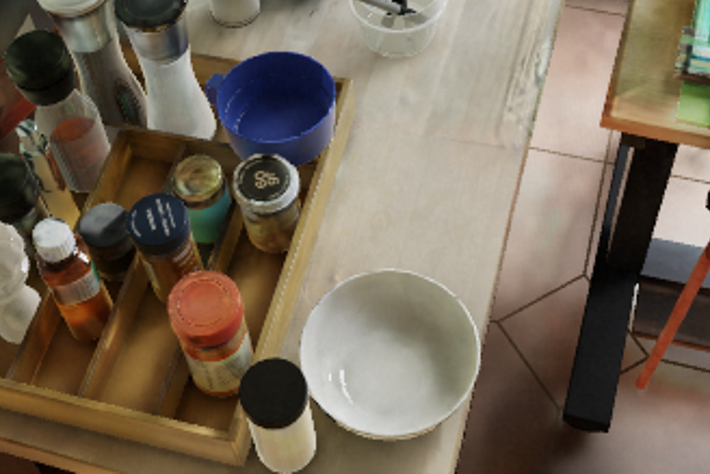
the salt grinder seen at (185,104)/the jar seen at (273,382) farther from lens: the salt grinder
width of the white bowl seen at (377,364): 13.9 cm
